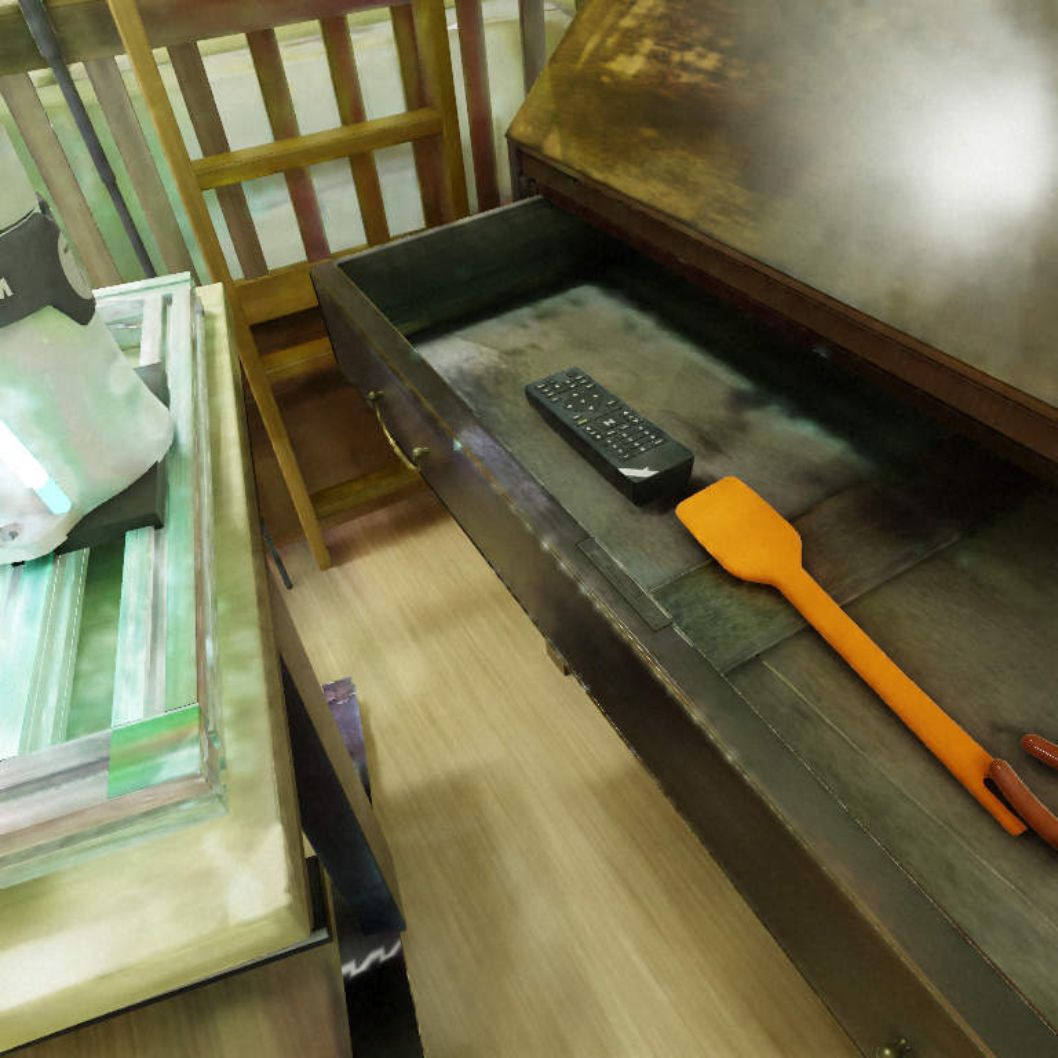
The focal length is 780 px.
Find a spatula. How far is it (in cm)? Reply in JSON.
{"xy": [745, 518], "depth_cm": 49.9}
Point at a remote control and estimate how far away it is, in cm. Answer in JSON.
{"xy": [644, 460], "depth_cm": 54.4}
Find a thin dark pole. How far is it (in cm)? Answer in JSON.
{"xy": [77, 109], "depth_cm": 93.8}
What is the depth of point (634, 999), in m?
0.93
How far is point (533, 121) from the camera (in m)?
0.71
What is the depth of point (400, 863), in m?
1.07
